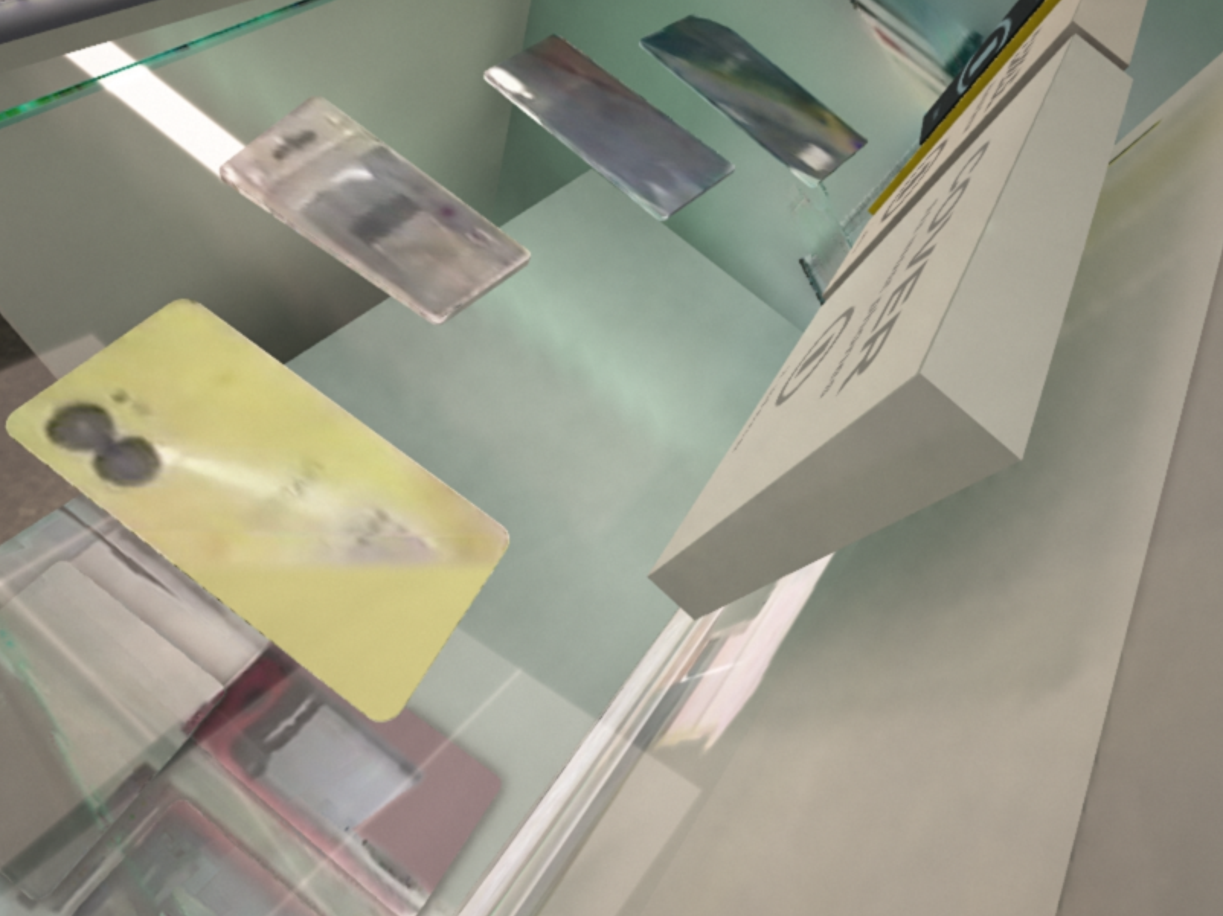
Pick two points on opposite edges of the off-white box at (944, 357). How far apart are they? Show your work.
True size ≈ 20.0 cm
Edges: (705, 615), (1100, 189)
Size in pixels = √((1100 − 705)² + (615 − 189)²) = 581 px
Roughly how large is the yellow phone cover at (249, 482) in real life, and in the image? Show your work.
True size ≈ 17.0 cm
Edges: (87, 360), (451, 633)
Size in pixels = √((451 − 87)² + (633 − 360)²) = 455 px
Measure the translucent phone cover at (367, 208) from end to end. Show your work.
True size ≈ 13.2 cm
Edges: (264, 132), (483, 295)
Size in pixels = √((483 − 264)² + (295 − 132)²) = 273 px
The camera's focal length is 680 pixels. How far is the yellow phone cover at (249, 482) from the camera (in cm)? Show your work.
Depth = focal length × true size ÷ size in pixels = 680 × 17.0 ÷ 455 = 25.4 cm
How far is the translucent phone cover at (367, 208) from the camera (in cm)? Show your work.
Depth = focal length × true size ÷ size in pixels = 680 × 13.2 ÷ 273 = 32.9 cm
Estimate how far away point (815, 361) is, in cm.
28.3
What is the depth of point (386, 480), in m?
0.272
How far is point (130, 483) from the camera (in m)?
0.242
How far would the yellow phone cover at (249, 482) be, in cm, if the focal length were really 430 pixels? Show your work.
Depth = focal length × true size ÷ size in pixels = 430 × 17.0 ÷ 455 = 16.1 cm
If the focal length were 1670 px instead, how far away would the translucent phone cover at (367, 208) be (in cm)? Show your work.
Depth = focal length × true size ÷ size in pixels = 1670 × 13.2 ÷ 273 = 80.7 cm
